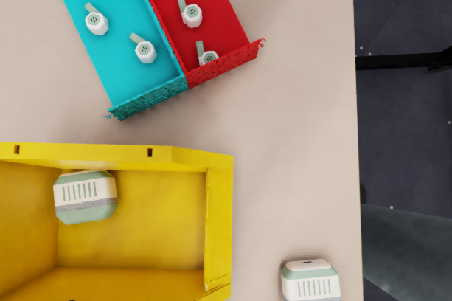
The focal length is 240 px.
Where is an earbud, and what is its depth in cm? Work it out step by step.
Pixel: (145, 48)
Edge pixels: (137, 35), (151, 62)
Size in the image = sqrt((151 - 137)^2 + (62 - 35)^2) = 30 px
Actual size: about 2.9 cm
Distance = focal length * actual size / size in the image = 240 * 2.9 / 30 = 23.2 cm
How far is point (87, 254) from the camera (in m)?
0.217
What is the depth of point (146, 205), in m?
0.220
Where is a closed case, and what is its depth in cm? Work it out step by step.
Pixel: (315, 295)
Edge pixels: (282, 291), (339, 285)
Size in the image = sqrt((339 - 282)^2 + (291 - 285)^2) = 57 px
Actual size: about 4.8 cm
Distance = focal length * actual size / size in the image = 240 * 4.8 / 57 = 20.2 cm
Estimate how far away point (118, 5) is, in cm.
23.1
